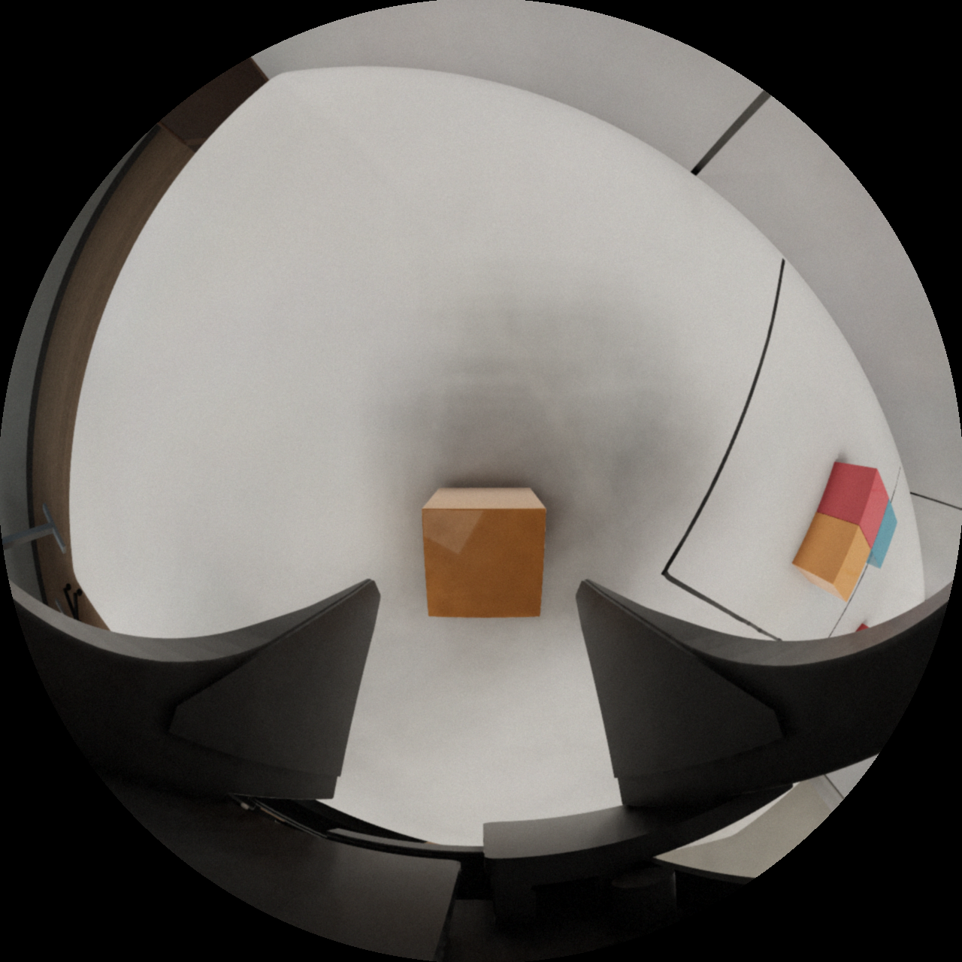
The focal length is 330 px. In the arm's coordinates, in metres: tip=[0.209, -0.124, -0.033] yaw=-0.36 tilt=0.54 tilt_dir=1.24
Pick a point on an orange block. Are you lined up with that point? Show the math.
Orange block: at (491, 536)
Spot straight below the gripper: (479, 556)
Offset right in the image ≈ 0.004 m
Offset up in the image ≈ 0.023 m
Image right, in the arm's axes = (cos(yaw), sin(yaw)) = (cos(-0.36), sin(-0.36)) = (0.936, -0.352)
Image up, in the arm's axes = (-sin(yaw), cos(yaw)) = (0.352, 0.936)
Move = offset right × image right + offset up × image up = 0.004 × (0.936, -0.352) + 0.023 × (0.352, 0.936) = (0.012, 0.020) m
New position = tip + move = (0.209, -0.124) + (0.012, 0.020) = (0.221, -0.104) m
Length of the move = √(0.012² + 0.020²) = 0.023 m
Lined up (within 0.02 m)? 0.023 ≥ 0.02, so no
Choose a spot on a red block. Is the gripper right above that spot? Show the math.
Red block: at (842, 494)
Spot straight below the gripper: (479, 556)
Offset right in the image ≈ 0.236 m
Offset up in the image ≈ 0.029 m
Image right, in the arm's axes = (cos(yaw), sin(yaw)) = (cos(-0.36), sin(-0.36)) = (0.936, -0.352)
Image up, in the arm's axes = (-sin(yaw), cos(yaw)) = (0.352, 0.936)
Move = offset right × image right + offset up × image up = 0.236 × (0.936, -0.352) + 0.029 × (0.352, 0.936) = (0.231, -0.056) m
New position = tip + move = (0.209, -0.124) + (0.231, -0.056) = (0.440, -0.180) m
Length of the move = √(0.231² + (-0.056)²) = 0.238 m
Lined up (within 0.02 m)? 0.238 ≥ 0.02, so no
